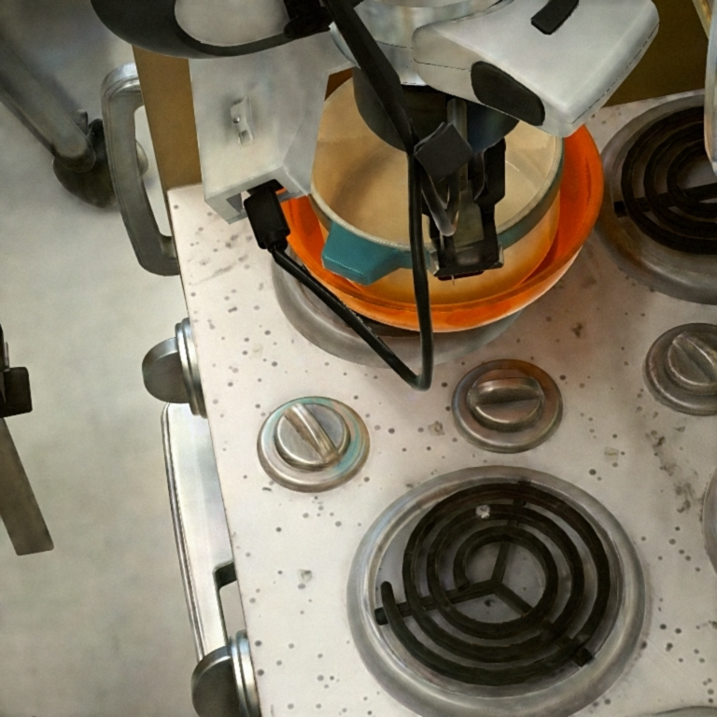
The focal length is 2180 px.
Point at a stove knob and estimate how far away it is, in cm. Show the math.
Location: (305, 427)
Endpoints: (274, 431), (350, 443)
Span in the image = sqrt((350 - 274)**2 + (443 - 431)**2) = 77 px
Actual span ~ 3.7 cm
Distance from the camera = focal length * actual span / span in the image = 2180 * 3.7 / 77 = 104.8 cm
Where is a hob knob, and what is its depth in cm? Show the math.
Location: (505, 403)
Endpoints: (466, 400), (544, 400)
Span in the image = 544 - 466 = 78 px
Actual span ~ 3.7 cm
Distance from the camera = focal length * actual span / span in the image = 2180 * 3.7 / 78 = 103.4 cm
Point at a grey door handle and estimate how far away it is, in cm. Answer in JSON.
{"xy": [137, 219], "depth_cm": 122.9}
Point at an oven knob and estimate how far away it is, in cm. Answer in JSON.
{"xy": [215, 698], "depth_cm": 102.3}
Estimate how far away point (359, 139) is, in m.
1.094
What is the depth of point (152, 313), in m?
1.828
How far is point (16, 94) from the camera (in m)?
1.848
